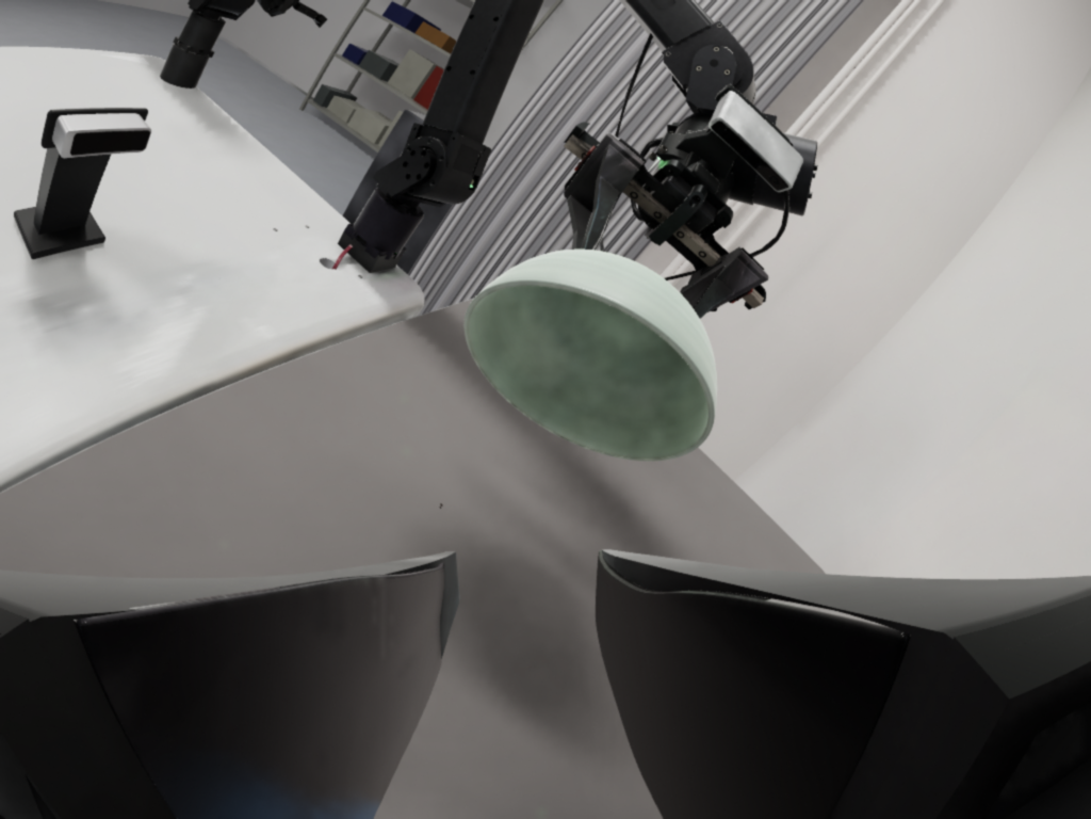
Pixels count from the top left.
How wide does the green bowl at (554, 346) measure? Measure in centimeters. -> Somewhere near 11.6 centimeters.
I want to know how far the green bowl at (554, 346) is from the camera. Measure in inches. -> The camera is 12.0 inches from the green bowl at (554, 346).
